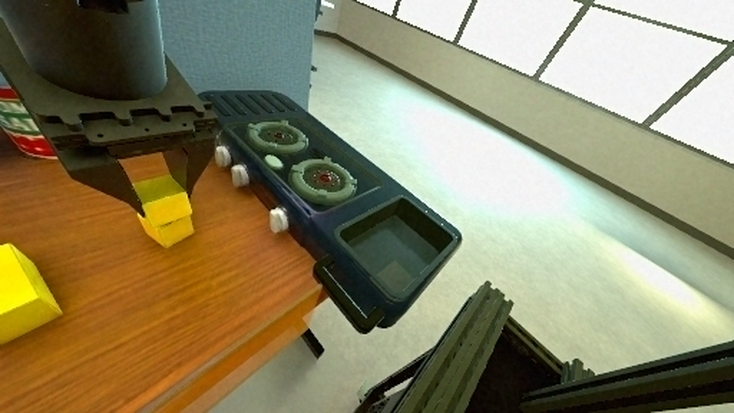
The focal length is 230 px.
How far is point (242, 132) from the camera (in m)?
0.342
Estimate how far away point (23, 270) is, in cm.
16.5
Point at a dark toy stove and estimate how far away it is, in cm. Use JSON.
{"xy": [349, 222], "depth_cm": 27.0}
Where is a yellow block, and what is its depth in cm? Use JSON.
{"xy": [162, 202], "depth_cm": 19.3}
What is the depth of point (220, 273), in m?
0.230
